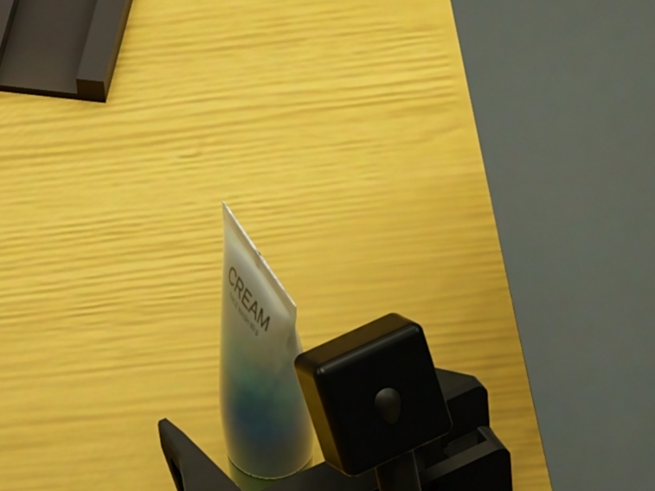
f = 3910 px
the black cradle seen at 67,32 camera distance: 1.61 meters
the point at 232,434 depth value: 1.42 meters
viewer distance to the point at 253,308: 1.37 meters
larger camera distance the point at 436,465 or the point at 36,76: the point at 36,76
the point at 317,402 z-depth: 1.30 meters
